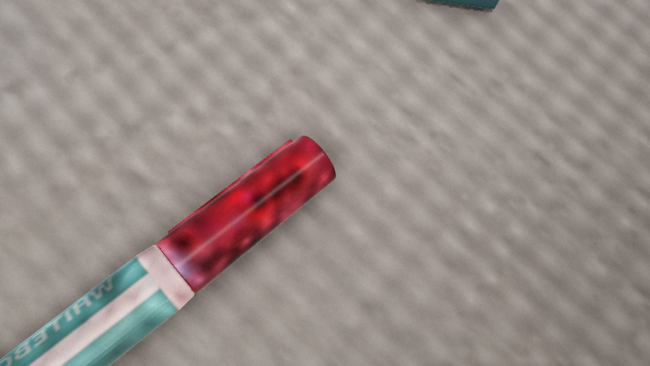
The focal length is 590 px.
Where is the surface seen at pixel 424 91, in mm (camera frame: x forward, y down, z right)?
(173, -27, 29)

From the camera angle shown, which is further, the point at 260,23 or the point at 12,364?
the point at 260,23

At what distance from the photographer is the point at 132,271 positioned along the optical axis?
0.439 feet

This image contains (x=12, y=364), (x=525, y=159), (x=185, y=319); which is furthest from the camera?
(x=525, y=159)

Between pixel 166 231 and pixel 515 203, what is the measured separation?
3.76 inches

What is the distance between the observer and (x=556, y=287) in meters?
0.16

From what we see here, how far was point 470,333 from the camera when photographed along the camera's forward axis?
0.15 m

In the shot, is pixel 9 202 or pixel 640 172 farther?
pixel 640 172

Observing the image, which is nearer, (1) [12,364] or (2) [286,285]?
(1) [12,364]

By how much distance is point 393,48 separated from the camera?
176 mm

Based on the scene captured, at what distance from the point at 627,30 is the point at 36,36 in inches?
7.00

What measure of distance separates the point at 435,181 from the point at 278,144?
45mm

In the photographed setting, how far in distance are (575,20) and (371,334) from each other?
0.12m

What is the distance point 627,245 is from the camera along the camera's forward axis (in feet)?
0.55

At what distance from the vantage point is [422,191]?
0.16 m

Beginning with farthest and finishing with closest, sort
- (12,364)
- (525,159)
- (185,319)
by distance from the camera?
(525,159)
(185,319)
(12,364)

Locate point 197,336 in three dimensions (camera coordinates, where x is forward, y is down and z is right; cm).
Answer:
(14.6, 3.8, -3.1)

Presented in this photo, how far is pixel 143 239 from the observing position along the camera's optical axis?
0.497ft

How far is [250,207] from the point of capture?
141 mm

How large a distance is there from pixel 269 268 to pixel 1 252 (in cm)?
6.6

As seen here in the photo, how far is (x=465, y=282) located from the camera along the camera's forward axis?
0.16 m

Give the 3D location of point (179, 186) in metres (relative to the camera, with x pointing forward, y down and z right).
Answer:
(0.157, 0.001, -0.039)

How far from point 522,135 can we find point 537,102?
0.01 m
